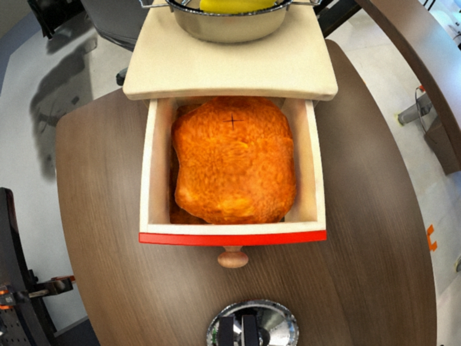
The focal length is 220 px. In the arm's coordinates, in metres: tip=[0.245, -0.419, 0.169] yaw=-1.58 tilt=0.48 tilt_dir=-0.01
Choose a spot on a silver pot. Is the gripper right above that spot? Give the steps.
Silver pot: pixel (202, 28)
Where the gripper would land: (235, 281)
Offset right in the picture ≈ -0.022 m
Offset up in the picture ≈ 0.182 m
Picture right, in the arm's axes = (cos(yaw), sin(yaw)) = (cos(-1.58), sin(-1.58)) = (-0.009, -1.000)
Picture up, in the arm's axes = (-sin(yaw), cos(yaw)) = (1.000, -0.009)
Move = offset right × picture right + offset up × picture up = -0.022 × (-0.009, -1.000) + 0.182 × (1.000, -0.009) = (0.182, 0.020) m
Goal = tip + move = (0.245, -0.419) + (0.182, 0.020) = (0.427, -0.399) m
Length of the move = √(0.182² + 0.020²) = 0.183 m
Lined up (within 0.02 m)? 0.183 ≥ 0.02, so no
